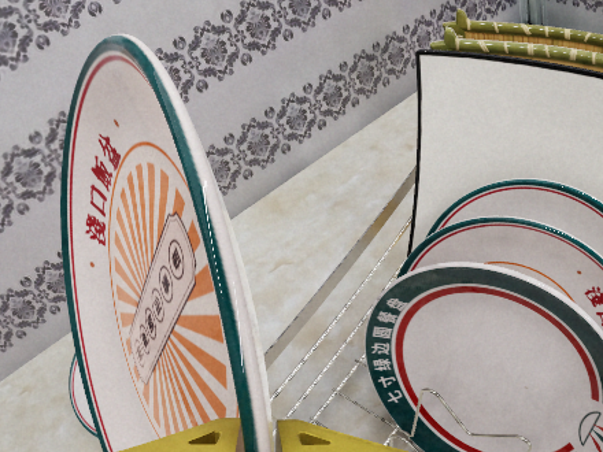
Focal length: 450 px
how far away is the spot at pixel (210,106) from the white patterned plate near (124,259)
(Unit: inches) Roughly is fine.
That's roughly 13 inches.
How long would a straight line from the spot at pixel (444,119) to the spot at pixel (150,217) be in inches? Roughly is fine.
I get 9 inches.
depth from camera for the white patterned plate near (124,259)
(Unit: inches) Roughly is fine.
Looks like 7 inches.
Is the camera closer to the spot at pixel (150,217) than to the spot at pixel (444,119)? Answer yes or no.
Yes.
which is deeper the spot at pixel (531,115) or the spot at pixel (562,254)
The spot at pixel (531,115), I'd say.
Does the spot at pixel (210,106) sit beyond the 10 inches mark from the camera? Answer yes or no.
Yes.
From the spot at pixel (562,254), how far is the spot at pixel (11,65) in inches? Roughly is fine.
My estimate is 18 inches.
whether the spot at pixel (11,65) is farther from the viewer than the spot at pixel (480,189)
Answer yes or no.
Yes.
